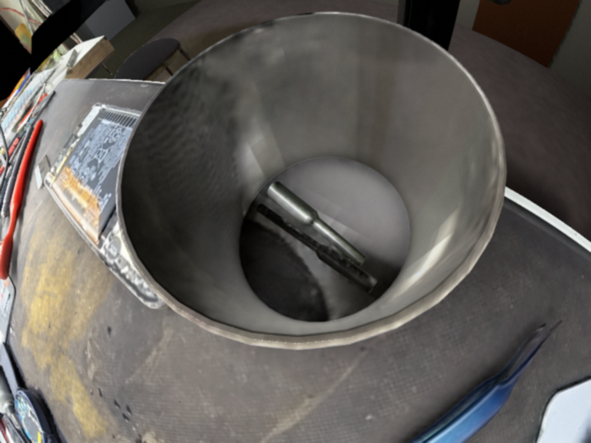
> between the red toothbrush @ column 21, row 181 and the blue tweezers @ column 462, row 421 which is further from camera
Tell me briefly.
The more distant is the red toothbrush.
> between the surface at column 143, row 375 and the gray metal cup @ column 391, row 93 which is further from camera
Tell me briefly.
The more distant is the surface at column 143, row 375.
> between the surface at column 330, row 213 and the surface at column 15, row 190 which is further from camera
Tell me briefly.
The more distant is the surface at column 15, row 190.
> between the surface at column 18, row 248 and the surface at column 556, row 199 which is further from camera
Tell me briefly.
The more distant is the surface at column 556, row 199.
